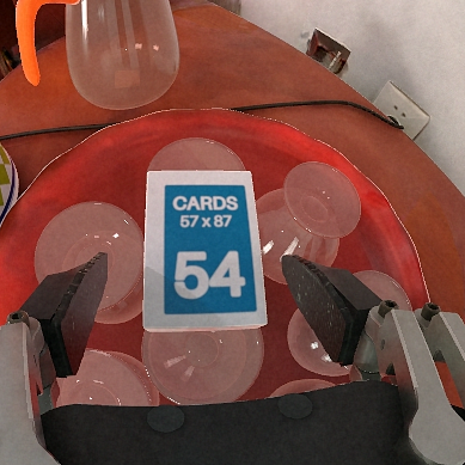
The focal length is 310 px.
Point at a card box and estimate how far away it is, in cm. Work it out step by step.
Pixel: (182, 275)
Edge pixels: (144, 251), (260, 251)
Apparent size = 260 - 144 = 116 px
Real size ≈ 5.2 cm
Distance = focal length · real size / apparent size = 310 · 5.2 / 116 = 13.9 cm
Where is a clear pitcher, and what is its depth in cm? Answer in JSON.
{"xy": [114, 42], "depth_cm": 22.7}
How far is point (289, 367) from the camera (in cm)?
21.8
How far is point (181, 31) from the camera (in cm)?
37.8
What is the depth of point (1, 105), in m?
0.31
